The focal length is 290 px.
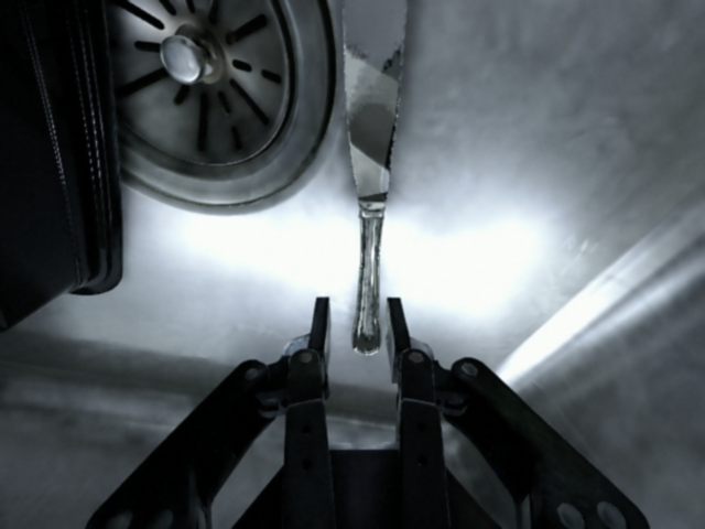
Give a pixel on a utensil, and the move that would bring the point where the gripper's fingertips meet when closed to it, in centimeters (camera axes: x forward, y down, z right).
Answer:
[371,44], offset (-6.3, -9.7, 0.3)

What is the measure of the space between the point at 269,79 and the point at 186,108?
0.144 feet

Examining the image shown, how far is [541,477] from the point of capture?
0.078m

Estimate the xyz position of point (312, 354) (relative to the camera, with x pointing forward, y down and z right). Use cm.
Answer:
(11.4, 3.5, -1.6)

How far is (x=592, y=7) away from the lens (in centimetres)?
9.2

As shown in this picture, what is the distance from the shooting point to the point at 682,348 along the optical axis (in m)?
0.141

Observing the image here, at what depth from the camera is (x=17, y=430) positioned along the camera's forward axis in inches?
9.07

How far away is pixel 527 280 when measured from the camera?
166 mm

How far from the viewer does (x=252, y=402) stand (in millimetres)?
121

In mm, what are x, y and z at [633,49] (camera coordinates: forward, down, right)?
(98, -72, 95)

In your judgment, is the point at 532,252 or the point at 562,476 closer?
the point at 562,476

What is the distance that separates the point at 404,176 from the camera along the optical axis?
13.0cm

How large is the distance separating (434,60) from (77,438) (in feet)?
1.169

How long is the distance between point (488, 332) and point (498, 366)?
46 millimetres

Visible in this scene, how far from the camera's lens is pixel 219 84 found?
13.1cm

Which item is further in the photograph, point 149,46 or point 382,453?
point 149,46

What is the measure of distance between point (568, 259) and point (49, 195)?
238mm

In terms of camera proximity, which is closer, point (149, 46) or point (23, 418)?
point (149, 46)
